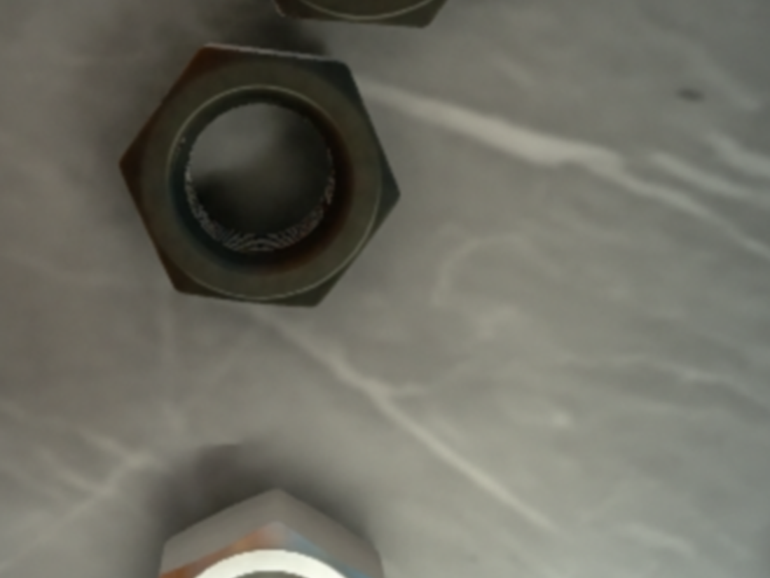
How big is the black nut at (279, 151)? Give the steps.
Real size ≈ 2.7 cm
Edges: (176, 289), (345, 63)
Size in the image = √((345 - 176)² + (289 - 63)²) = 282 px
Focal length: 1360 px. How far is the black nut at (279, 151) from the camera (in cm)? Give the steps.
Depth = focal length · real size / size in the image = 1360 · 2.7 / 282 = 13.0 cm
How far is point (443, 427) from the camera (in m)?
0.146
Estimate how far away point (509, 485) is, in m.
0.148
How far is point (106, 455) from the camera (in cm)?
14.7
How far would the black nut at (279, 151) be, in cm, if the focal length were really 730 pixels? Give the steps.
Depth = focal length · real size / size in the image = 730 · 2.7 / 282 = 7.0 cm
